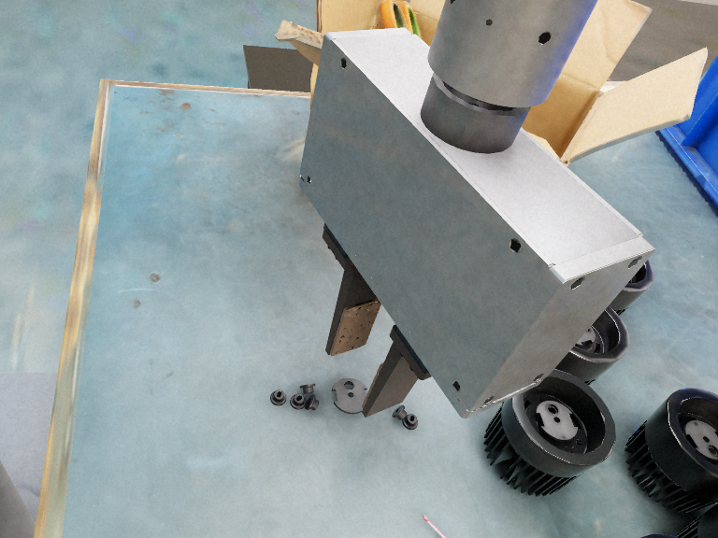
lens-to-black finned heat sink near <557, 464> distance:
0.300 meters
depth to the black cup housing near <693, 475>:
0.320 meters
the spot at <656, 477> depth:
0.352 meters
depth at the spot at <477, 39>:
0.170 meters
